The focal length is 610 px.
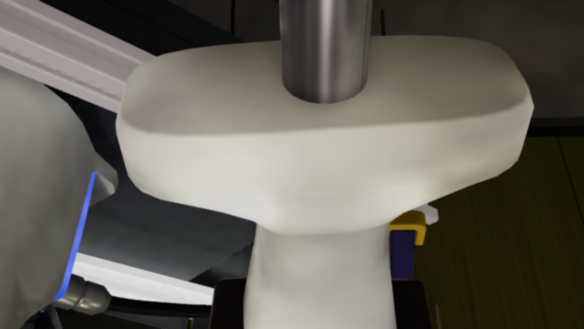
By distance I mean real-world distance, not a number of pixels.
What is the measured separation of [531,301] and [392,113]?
4.892 feet

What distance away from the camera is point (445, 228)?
60.12 inches

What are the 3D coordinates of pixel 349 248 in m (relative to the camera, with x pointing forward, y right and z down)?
(0.087, 0.008, 0.012)

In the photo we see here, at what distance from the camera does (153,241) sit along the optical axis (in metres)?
0.49

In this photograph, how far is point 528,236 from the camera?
1511 millimetres

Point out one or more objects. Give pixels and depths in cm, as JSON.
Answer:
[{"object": "white handled sharpening steel", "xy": [335, 140], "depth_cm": 6.9}]

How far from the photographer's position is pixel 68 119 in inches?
12.45

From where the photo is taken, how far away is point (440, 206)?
61.54 inches

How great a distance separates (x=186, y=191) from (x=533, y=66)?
164.5 cm

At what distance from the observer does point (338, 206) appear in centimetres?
7.5

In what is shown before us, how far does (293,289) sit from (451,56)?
40 mm

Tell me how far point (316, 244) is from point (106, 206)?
15.15 inches

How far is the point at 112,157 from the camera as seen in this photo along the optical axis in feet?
1.28

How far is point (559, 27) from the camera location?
1.46 meters

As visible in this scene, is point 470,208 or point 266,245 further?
point 470,208

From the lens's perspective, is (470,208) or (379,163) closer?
(379,163)

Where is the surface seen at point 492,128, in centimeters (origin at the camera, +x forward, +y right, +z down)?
(7.1, 2.3, -0.4)

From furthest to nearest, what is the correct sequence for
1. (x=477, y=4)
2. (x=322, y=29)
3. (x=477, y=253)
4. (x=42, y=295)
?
1. (x=477, y=253)
2. (x=477, y=4)
3. (x=42, y=295)
4. (x=322, y=29)
